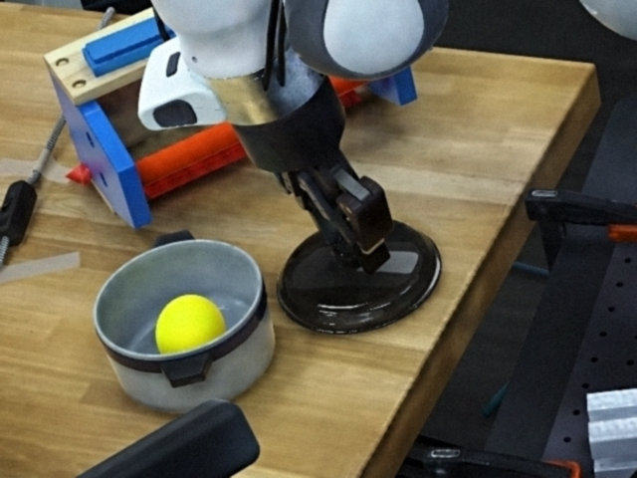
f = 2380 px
pixel (585, 36) distance from lens: 10.6 ft.
the black lamp cord switch near (22, 200) z-depth: 6.2 ft.
nearer the camera, pixel (361, 165) or pixel (515, 355): Pixel (361, 165).
pixel (40, 74) depth from viewpoint: 6.8 ft.
far object pixel (605, 144) vs pixel (565, 15): Pixel (565, 15).
